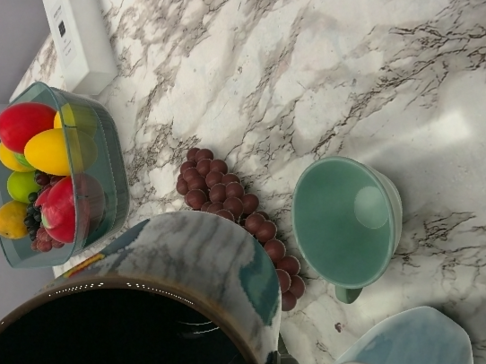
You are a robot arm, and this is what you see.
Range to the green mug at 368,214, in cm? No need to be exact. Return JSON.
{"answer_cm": 32}
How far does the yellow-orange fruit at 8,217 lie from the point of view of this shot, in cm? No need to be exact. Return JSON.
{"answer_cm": 66}
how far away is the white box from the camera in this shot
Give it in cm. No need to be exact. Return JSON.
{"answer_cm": 54}
